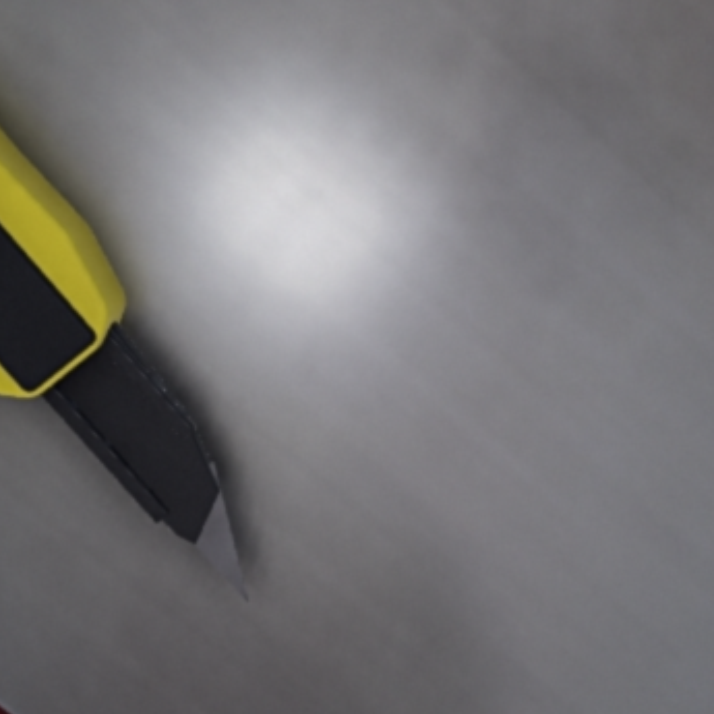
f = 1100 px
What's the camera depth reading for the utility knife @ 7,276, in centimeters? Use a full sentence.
The depth at the utility knife @ 7,276 is 22.4 cm.
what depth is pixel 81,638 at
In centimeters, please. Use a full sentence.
The distance between the camera and pixel 81,638 comes out to 26.1 cm.
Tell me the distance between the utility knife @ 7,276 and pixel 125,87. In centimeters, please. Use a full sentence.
Going straight from the utility knife @ 7,276 to pixel 125,87 covers 4.5 cm.
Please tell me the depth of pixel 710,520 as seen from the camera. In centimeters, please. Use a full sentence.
The depth of pixel 710,520 is 24.1 cm.
